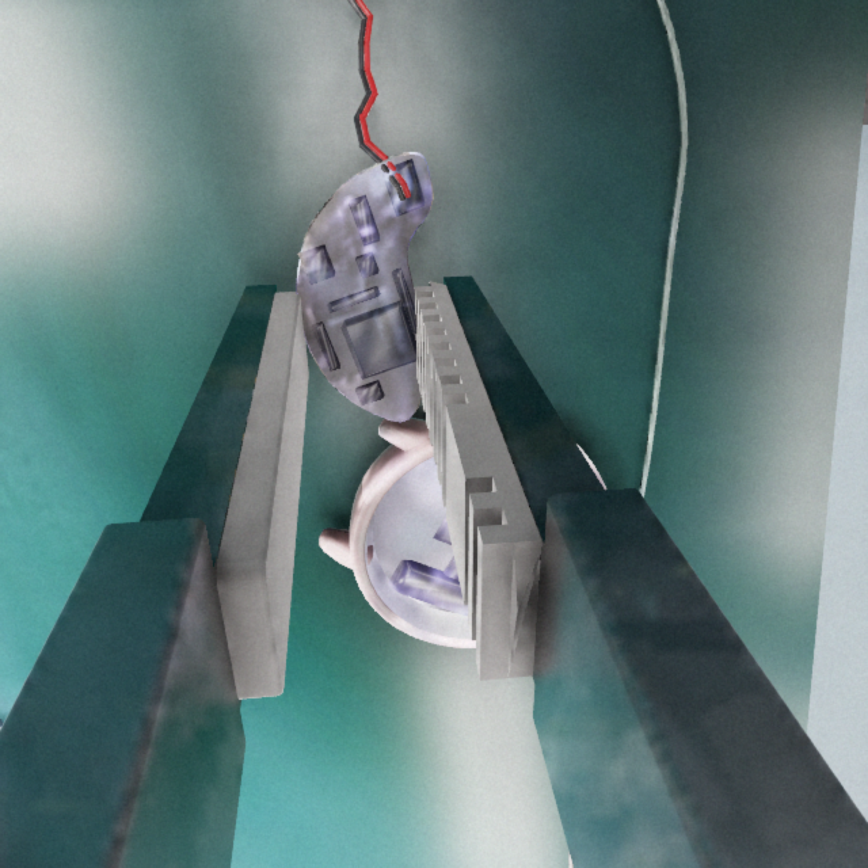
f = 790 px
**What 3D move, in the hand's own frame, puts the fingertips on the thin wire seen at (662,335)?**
right by 4.6 centimeters, then down by 0.9 centimeters, then forward by 1.5 centimeters

